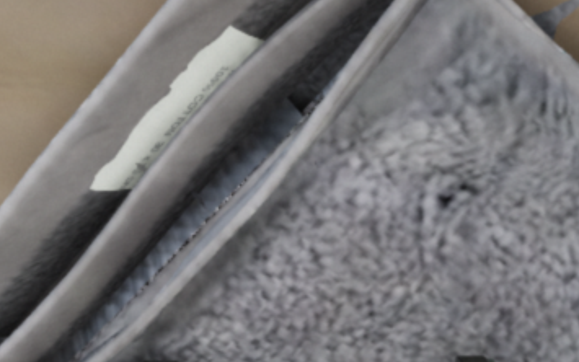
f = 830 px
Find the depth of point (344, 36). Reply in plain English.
Maybe 6.6 inches.
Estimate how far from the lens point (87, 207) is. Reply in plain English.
Estimated at 6.2 inches.
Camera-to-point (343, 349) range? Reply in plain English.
That's 6.7 inches.
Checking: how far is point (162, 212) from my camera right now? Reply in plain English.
Close to 6.6 inches.
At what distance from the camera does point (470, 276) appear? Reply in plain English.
It's about 6.5 inches away.
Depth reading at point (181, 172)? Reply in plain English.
6.4 inches or so.
